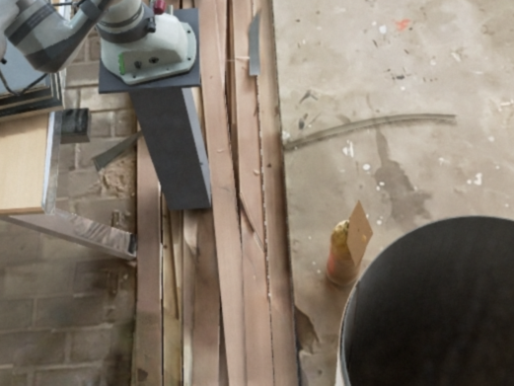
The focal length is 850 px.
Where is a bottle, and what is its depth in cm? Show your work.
Position in the image: (341, 271)
Edges: (330, 236), (365, 248)
Apparent size = sqrt((365 - 330)**2 + (248 - 236)**2) = 37 px
Actual size ~ 9.6 cm
Depth = focal length * actual size / apparent size = 850 * 9.6 / 37 = 220.5 cm
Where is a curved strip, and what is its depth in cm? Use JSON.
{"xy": [333, 129], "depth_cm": 267.5}
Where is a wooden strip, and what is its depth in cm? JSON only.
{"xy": [272, 215], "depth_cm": 260.2}
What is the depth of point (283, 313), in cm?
244.9
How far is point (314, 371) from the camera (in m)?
2.314
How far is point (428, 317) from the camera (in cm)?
154.0
